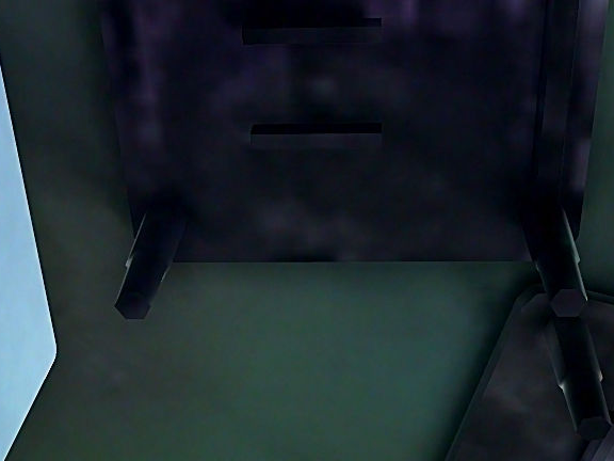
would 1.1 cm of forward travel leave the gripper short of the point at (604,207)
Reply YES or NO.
YES
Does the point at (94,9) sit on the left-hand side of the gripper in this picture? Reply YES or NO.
YES
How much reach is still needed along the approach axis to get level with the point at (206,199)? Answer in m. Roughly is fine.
0.02 m
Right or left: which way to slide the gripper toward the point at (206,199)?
Left
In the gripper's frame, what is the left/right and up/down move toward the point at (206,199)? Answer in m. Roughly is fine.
Left by 0.02 m, then down by 0.01 m
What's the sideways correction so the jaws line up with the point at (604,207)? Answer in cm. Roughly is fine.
Right by 2 cm
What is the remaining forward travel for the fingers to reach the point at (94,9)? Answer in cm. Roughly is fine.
2 cm
